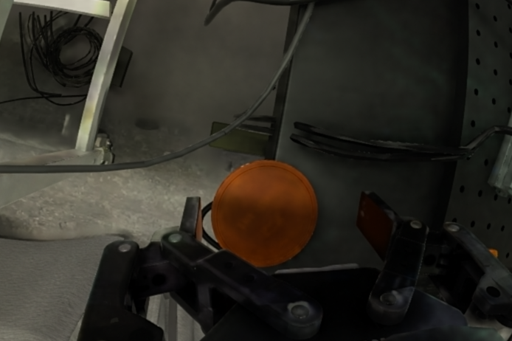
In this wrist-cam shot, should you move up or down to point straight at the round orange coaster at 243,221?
down

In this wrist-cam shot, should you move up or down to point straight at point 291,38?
up

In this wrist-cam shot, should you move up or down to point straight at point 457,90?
up

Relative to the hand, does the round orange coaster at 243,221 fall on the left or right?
left

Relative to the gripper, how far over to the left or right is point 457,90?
15.1 cm right

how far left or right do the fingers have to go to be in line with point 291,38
1.4 cm right

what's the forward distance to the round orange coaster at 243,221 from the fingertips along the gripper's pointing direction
1.0 cm

